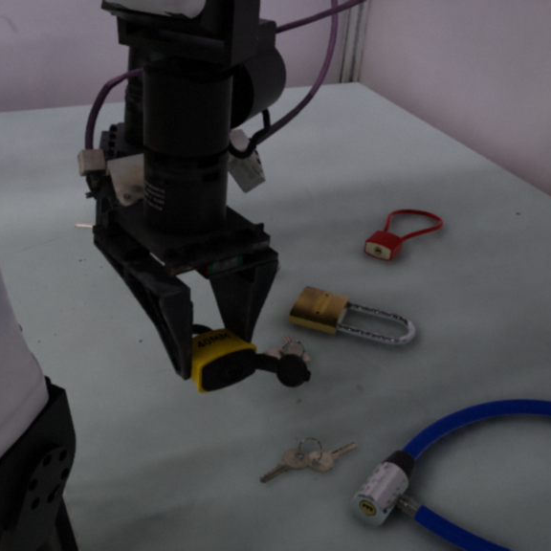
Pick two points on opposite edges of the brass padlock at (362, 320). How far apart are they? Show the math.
Real span ≈ 11.4 cm
Endpoints: (294, 303), (415, 334)
Span in pixels = √((415 - 294)² + (334 - 303)²) = 125 px
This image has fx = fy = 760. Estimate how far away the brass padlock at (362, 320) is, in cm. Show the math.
Depth = focal length · real span / span in pixels = 760 · 11.4 / 125 = 69.3 cm
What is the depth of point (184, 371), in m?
0.53
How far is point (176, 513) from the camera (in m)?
0.52
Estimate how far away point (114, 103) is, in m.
1.22
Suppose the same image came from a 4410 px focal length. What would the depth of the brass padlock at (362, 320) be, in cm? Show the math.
Depth = focal length · real span / span in pixels = 4410 · 11.4 / 125 = 402.2 cm
